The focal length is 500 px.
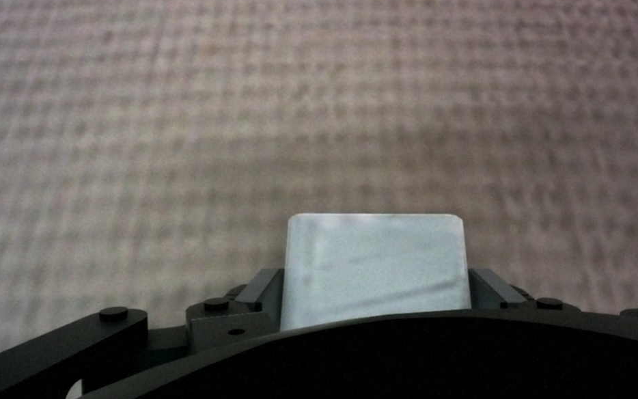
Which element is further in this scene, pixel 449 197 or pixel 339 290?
pixel 449 197

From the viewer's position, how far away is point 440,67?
8.11 inches

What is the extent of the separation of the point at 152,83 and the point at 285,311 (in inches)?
4.89

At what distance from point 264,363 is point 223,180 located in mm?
171

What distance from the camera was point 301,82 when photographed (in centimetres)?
20.7

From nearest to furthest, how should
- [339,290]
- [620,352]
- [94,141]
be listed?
1. [620,352]
2. [339,290]
3. [94,141]

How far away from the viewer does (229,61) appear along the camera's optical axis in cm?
21.4

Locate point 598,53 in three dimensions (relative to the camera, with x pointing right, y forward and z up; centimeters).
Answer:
(12.1, 20.4, 6.3)

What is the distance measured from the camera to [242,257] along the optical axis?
0.580ft

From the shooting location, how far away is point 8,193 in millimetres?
194

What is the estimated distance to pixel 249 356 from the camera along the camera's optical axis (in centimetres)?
2.2

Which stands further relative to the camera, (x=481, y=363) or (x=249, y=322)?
(x=249, y=322)

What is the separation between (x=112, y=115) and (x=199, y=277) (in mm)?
80

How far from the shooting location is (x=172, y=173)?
0.632ft

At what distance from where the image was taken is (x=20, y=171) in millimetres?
197

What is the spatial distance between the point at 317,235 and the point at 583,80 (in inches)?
5.40

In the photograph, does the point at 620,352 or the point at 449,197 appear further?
the point at 449,197

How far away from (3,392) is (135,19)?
19.4 centimetres

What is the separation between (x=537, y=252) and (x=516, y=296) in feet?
0.218

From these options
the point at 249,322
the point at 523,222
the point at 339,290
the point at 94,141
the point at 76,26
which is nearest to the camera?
the point at 249,322

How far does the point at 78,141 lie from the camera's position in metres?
0.201

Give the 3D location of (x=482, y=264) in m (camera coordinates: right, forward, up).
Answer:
(0.057, 0.169, -0.022)

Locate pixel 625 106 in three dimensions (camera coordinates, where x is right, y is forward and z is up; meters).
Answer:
(0.124, 0.192, 0.037)
